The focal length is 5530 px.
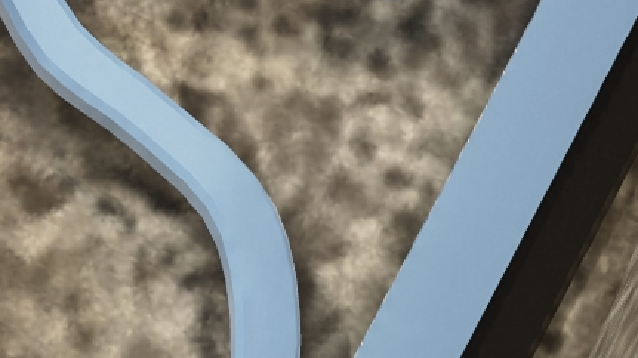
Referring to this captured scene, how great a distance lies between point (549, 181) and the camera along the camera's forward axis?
0.657 m

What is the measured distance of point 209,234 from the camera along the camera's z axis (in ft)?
2.166

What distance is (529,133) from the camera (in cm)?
65.7

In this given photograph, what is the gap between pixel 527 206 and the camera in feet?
2.152

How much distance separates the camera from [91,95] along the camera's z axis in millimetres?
640

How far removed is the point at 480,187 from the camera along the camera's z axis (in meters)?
0.653

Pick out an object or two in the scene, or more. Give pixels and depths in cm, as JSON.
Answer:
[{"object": "blue squeegee", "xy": [478, 256], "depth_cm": 65.3}]

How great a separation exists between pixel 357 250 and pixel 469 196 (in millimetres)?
17

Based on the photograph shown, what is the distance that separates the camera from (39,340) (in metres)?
0.654

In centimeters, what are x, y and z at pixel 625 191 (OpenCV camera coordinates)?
(3.7, 0.2, 66.8)

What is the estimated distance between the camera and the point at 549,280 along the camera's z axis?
659mm

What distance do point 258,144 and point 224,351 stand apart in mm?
26

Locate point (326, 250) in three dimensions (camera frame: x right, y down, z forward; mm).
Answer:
(1, 9, 662)
